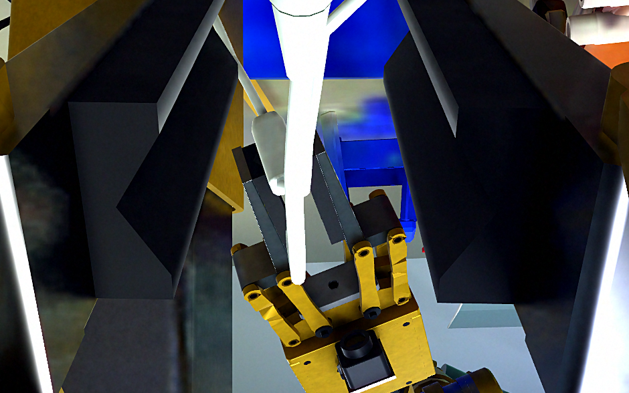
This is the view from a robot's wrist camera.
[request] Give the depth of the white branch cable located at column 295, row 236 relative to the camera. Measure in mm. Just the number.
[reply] 203
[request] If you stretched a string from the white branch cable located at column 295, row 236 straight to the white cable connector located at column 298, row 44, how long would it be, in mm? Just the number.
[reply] 70
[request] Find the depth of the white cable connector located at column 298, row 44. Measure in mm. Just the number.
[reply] 146
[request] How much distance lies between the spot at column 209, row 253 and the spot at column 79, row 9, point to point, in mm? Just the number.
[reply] 214
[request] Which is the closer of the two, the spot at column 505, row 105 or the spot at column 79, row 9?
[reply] spot at column 505, row 105
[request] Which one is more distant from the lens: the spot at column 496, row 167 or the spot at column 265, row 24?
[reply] spot at column 265, row 24
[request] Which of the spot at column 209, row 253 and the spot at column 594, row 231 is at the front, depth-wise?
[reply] spot at column 594, row 231
